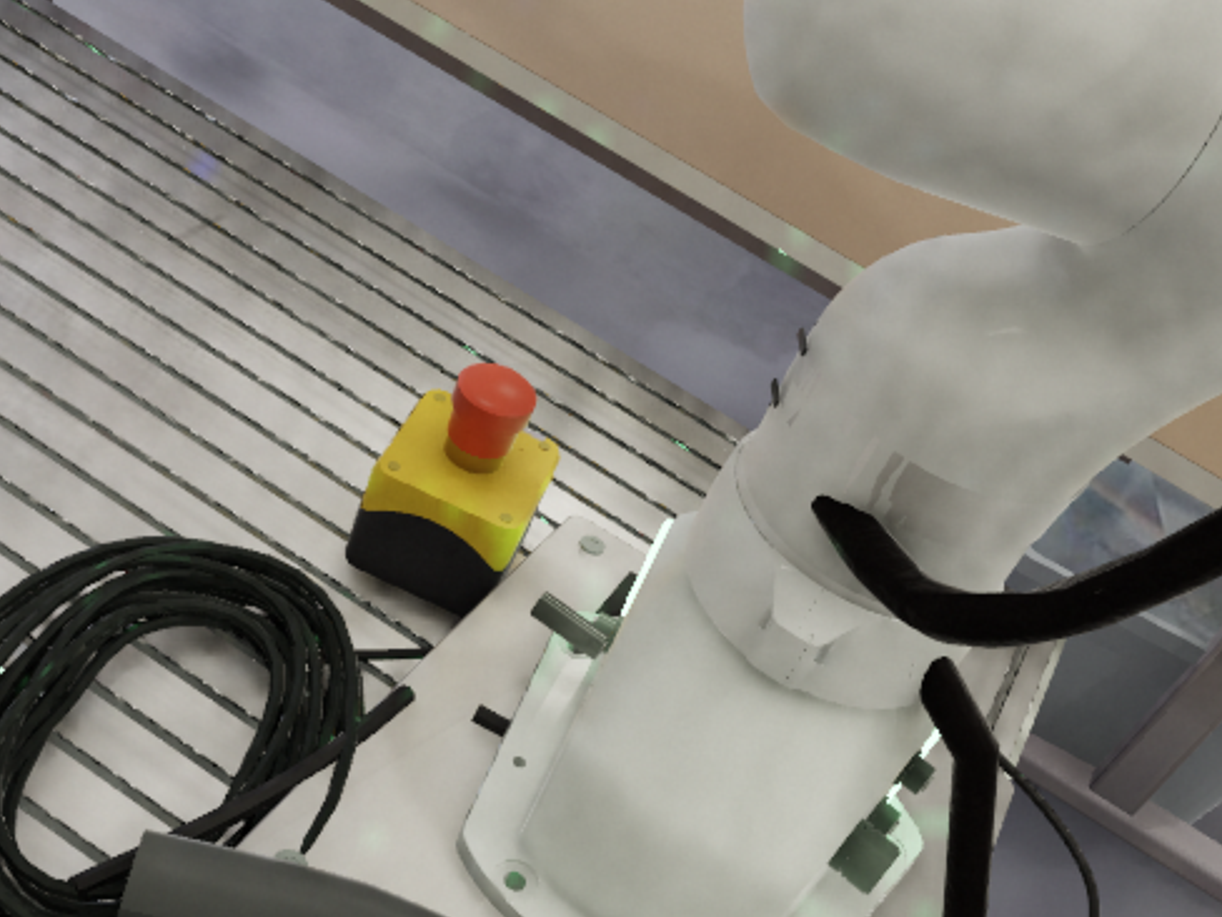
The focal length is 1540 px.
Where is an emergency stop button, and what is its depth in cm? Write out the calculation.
Location: (454, 549)
Edges: (408, 591), (510, 368)
Span in pixels = sqrt((510 - 408)^2 + (591 - 368)^2) = 245 px
Actual span: about 11.5 cm
Depth = focal length * actual span / span in pixels = 1540 * 11.5 / 245 = 72.3 cm
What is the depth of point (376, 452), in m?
0.790
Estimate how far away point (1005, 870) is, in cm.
181.4
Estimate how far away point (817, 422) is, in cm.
53.8
